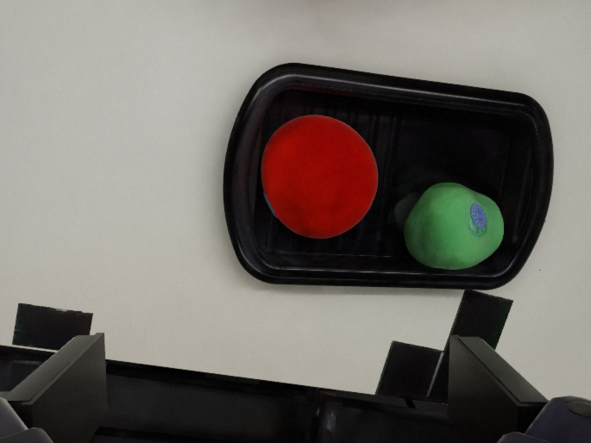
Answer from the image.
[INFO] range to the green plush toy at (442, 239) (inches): 14.2
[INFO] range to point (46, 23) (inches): 12.8
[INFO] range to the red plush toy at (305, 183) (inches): 12.4
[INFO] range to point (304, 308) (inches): 16.3
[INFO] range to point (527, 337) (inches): 18.6
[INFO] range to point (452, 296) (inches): 17.5
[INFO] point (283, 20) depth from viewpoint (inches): 14.2
